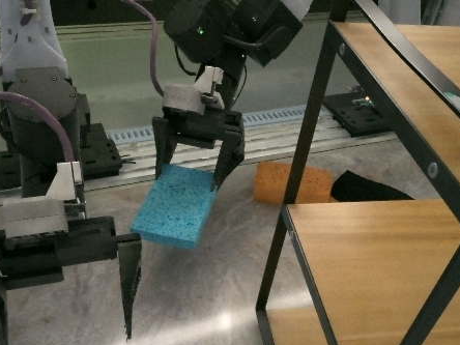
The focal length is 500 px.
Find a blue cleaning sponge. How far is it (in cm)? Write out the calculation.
Pixel: (187, 190)
Opposite edges: (148, 194), (206, 217)
Size in the image = sqrt((206 - 148)^2 + (217 - 194)^2) = 62 px
Physical size ≈ 7.8 cm
Depth = focal length * physical size / size in the image = 500 * 7.8 / 62 = 62.9 cm
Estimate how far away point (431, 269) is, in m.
0.418
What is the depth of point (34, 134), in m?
0.411
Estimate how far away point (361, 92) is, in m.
1.004
